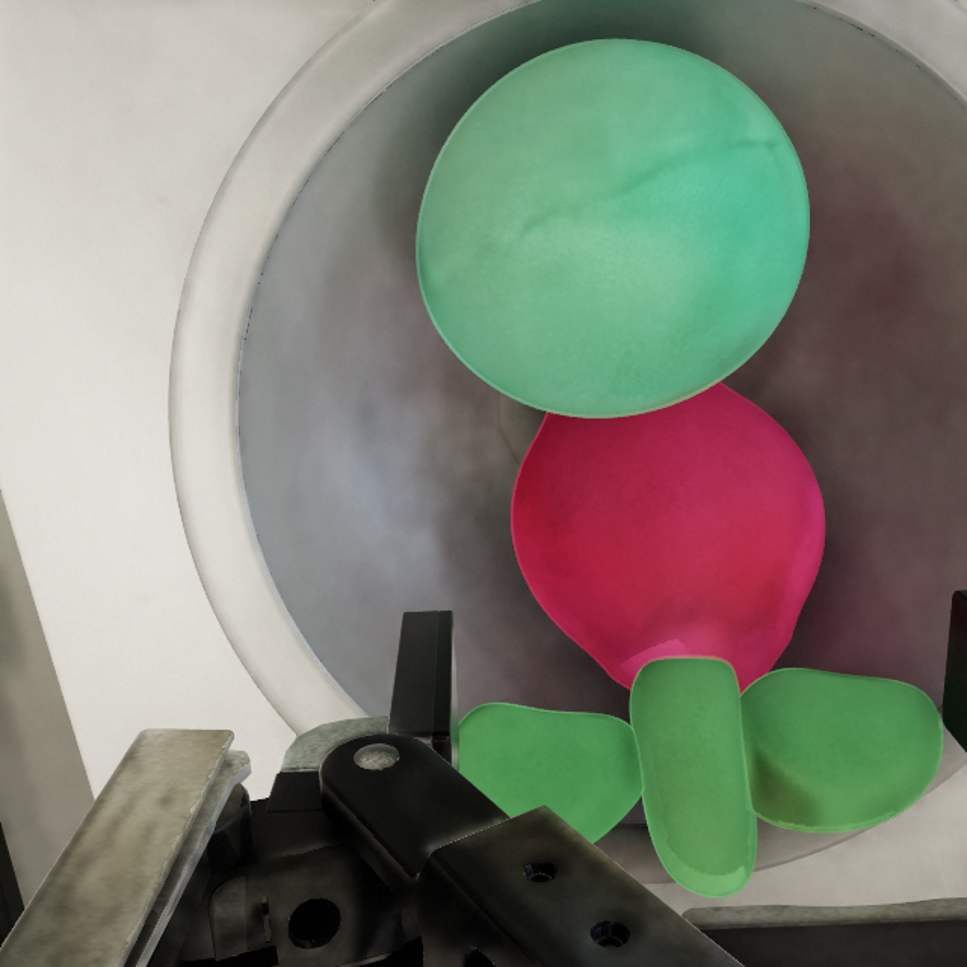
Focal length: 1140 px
How far should the jaws open to grab the round green toy seen at column 614, row 188, in centimetres? Digits only. 6.3
how far away is the round green toy seen at column 614, row 188 from the camera in this shot
In centimetres, please. Digits only. 17.2
